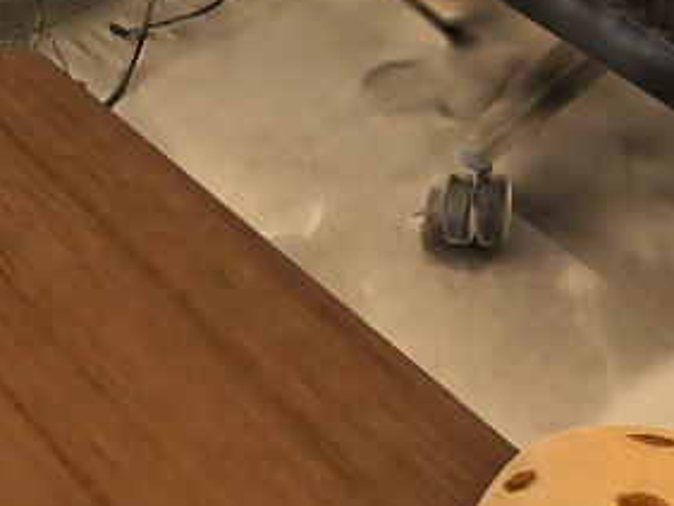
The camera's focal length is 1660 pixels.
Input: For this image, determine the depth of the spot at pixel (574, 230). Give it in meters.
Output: About 1.433 m
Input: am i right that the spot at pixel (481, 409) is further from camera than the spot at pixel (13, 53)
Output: Yes
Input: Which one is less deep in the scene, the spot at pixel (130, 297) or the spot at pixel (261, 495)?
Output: The spot at pixel (261, 495)
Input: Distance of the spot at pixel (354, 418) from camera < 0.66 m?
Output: Yes
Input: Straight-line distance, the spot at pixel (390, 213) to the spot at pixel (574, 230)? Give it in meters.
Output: About 0.163 m
